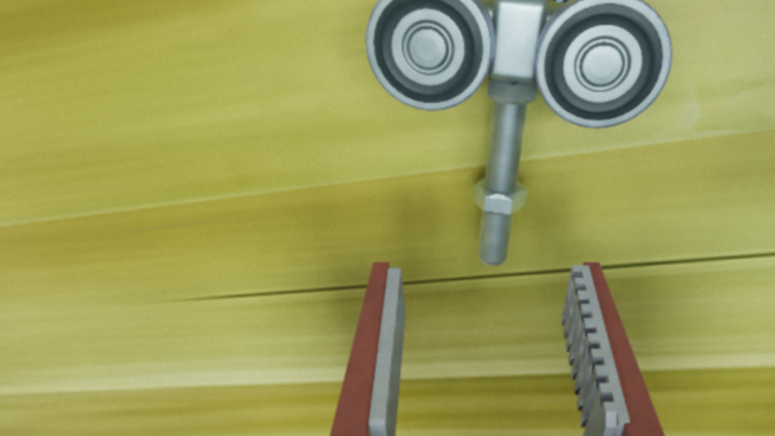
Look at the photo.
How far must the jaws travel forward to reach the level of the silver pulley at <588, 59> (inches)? 1.7 in
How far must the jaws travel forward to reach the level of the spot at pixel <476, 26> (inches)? 2.0 in
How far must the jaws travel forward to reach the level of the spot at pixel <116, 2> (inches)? 4.3 in
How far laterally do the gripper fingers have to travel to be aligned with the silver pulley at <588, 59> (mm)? Right by 27 mm
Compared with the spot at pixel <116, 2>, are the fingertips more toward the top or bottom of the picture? Bottom
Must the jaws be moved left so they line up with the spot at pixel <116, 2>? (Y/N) Y
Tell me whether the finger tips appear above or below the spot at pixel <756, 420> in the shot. Above
